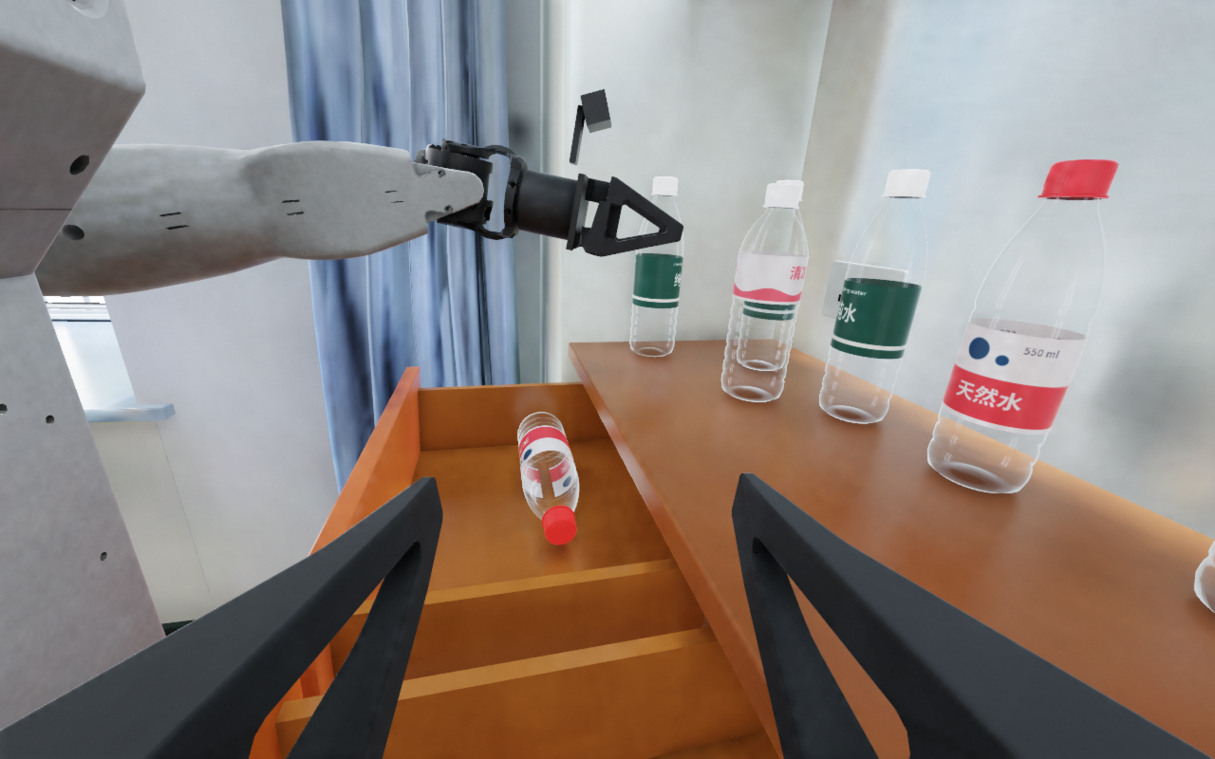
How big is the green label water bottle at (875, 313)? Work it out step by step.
True size ≈ 20.3 cm
Endpoints: (846, 421), (907, 196)
Size in the image = √((907 − 846)² + (421 − 196)²) = 233 px
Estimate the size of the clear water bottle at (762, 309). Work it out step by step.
True size ≈ 19.0 cm
Endpoints: (745, 400), (782, 207)
Size in the image = √((782 − 745)² + (400 − 207)²) = 197 px
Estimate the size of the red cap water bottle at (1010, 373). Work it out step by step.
True size ≈ 19.9 cm
Endpoints: (967, 487), (1077, 197)
Size in the image = √((1077 − 967)² + (487 − 197)²) = 310 px
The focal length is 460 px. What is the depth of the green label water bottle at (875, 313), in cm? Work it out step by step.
Distance from the camera = focal length × true size ÷ size in the image = 460 × 20.3 ÷ 233 = 40.1 cm
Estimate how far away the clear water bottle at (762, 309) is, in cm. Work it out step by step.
Distance from the camera = focal length × true size ÷ size in the image = 460 × 19.0 ÷ 197 = 44.4 cm
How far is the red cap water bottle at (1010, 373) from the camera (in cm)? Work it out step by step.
Distance from the camera = focal length × true size ÷ size in the image = 460 × 19.9 ÷ 310 = 29.5 cm
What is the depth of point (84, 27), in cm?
16.1
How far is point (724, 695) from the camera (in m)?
0.283
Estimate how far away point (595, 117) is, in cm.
40.7
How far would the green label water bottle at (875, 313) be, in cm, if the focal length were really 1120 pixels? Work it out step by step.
Distance from the camera = focal length × true size ÷ size in the image = 1120 × 20.3 ÷ 233 = 97.6 cm
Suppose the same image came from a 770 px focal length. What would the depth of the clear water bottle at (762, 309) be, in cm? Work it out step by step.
Distance from the camera = focal length × true size ÷ size in the image = 770 × 19.0 ÷ 197 = 74.3 cm
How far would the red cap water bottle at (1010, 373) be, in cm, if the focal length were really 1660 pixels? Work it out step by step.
Distance from the camera = focal length × true size ÷ size in the image = 1660 × 19.9 ÷ 310 = 106.6 cm
